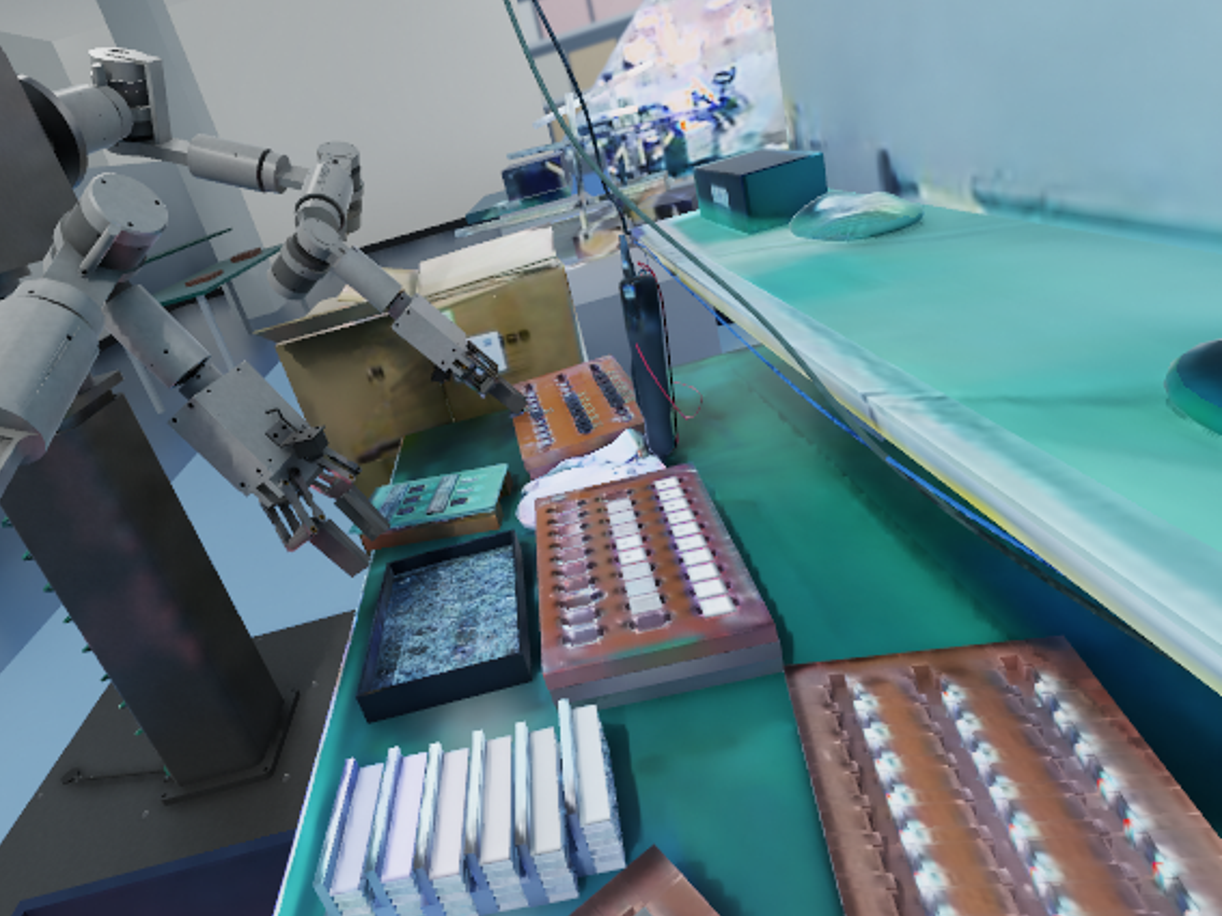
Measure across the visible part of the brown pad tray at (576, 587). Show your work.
True size: about 18.6 cm
Opposite edges: (538, 593), (736, 551)
Apparent size = sqrt((736 - 538)^2 + (593 - 551)^2) = 202 px
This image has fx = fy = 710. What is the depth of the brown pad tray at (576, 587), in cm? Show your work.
Depth = focal length * true size / apparent size = 710 * 18.6 / 202 = 65.4 cm
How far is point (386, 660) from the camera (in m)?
0.69
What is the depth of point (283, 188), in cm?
122.3
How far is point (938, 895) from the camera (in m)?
0.37
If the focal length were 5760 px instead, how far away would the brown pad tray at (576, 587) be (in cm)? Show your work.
Depth = focal length * true size / apparent size = 5760 * 18.6 / 202 = 530.4 cm
